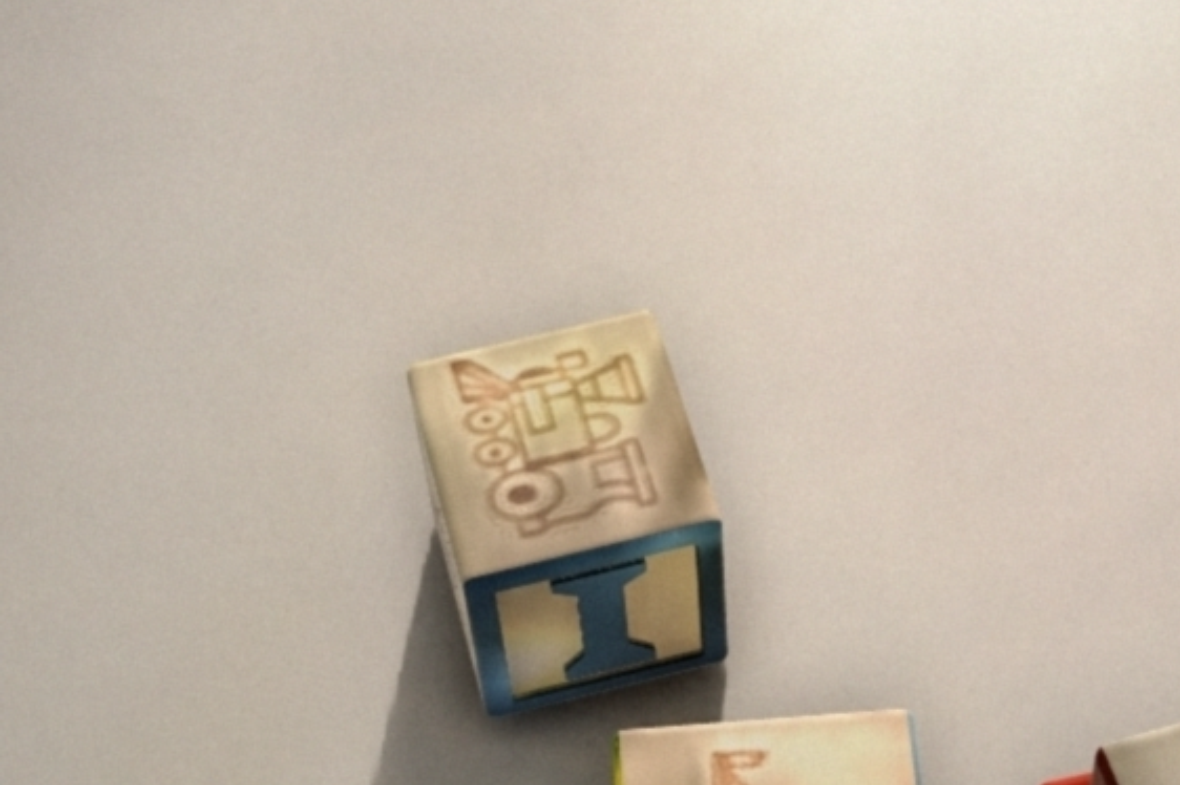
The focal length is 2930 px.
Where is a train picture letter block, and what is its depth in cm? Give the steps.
Pixel: (561, 578)
Opposite edges: (532, 336), (619, 686)
Size in pixels = √((619 - 532)² + (686 - 336)²) = 361 px
True size ≈ 4.1 cm
Distance = focal length · true size / size in pixels = 2930 · 4.1 / 361 = 33.3 cm
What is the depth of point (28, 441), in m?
0.356
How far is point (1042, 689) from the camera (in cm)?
33.1
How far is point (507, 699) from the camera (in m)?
0.328
